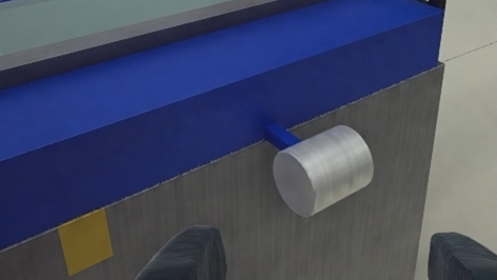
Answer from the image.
Give me the in-plane correction for aiming the gripper at the grey strip near [171, 25]. Give it in millimetres. Reply in plain English.
Go 38 mm left and 30 mm up.
To get my fingers lined up with the spot at pixel [458, 146], which way and how far do I move sideways? Give it in millimetres. Reply in plain English.
Estimate: 122 mm right.
Does the spot at pixel [194, 139] lie left or right of the jaws? Reply in plain English.
The spot at pixel [194, 139]? left.
